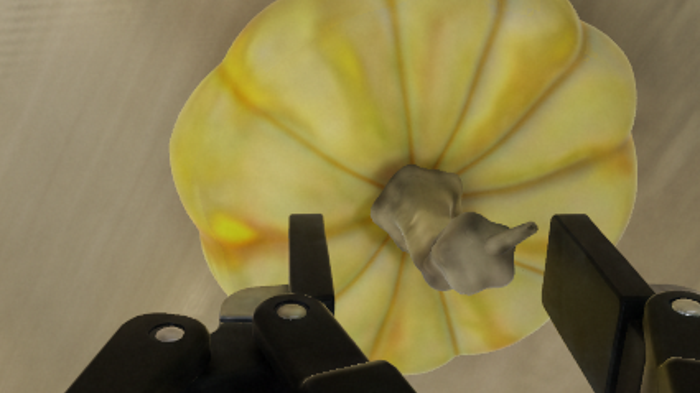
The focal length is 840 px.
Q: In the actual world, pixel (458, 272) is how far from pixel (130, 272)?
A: Looks like 6.4 inches.
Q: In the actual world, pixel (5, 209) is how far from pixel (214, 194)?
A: Looks like 4.0 inches.
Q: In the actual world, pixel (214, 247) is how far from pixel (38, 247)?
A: Looks like 3.5 inches.
